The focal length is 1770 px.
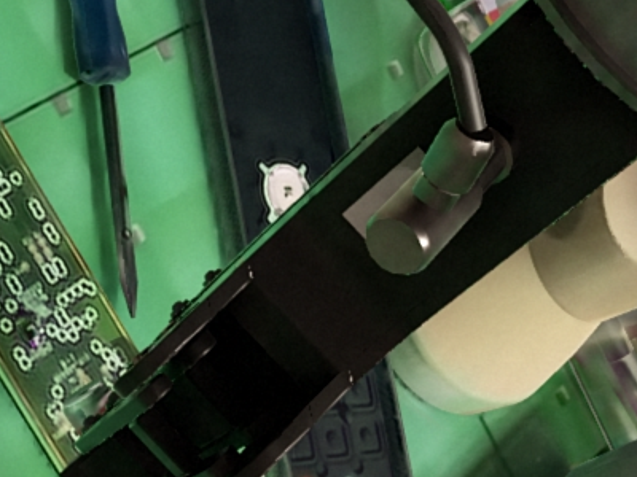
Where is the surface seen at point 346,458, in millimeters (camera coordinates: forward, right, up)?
(447, 7, -56)

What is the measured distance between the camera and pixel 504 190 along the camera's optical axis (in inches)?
9.67

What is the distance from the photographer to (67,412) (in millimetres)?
331

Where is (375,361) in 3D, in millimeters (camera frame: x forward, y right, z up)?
(266, 8, -18)

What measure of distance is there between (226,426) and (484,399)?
0.20 m

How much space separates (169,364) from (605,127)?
8.0cm

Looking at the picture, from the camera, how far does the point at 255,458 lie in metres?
0.26

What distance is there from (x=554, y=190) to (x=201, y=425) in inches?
3.08

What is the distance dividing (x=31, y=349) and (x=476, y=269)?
160 mm

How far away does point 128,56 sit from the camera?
42.3cm

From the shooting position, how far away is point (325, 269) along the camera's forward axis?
0.868ft

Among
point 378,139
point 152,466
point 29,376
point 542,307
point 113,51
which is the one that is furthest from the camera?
point 542,307

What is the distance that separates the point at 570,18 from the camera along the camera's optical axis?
0.722ft

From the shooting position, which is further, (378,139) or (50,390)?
(50,390)

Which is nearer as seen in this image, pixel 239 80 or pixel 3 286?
pixel 3 286

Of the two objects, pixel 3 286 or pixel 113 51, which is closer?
pixel 3 286

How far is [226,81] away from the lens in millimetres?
455

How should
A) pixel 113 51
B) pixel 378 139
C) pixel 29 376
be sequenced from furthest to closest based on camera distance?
pixel 113 51
pixel 29 376
pixel 378 139

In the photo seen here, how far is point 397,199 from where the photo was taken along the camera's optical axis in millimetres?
223

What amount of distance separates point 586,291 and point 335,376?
0.617 ft

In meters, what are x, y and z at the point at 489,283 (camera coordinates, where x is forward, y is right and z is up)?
(0.451, 0.043, -0.012)

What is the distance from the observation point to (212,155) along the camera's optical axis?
1.460 feet

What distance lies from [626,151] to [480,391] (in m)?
0.24
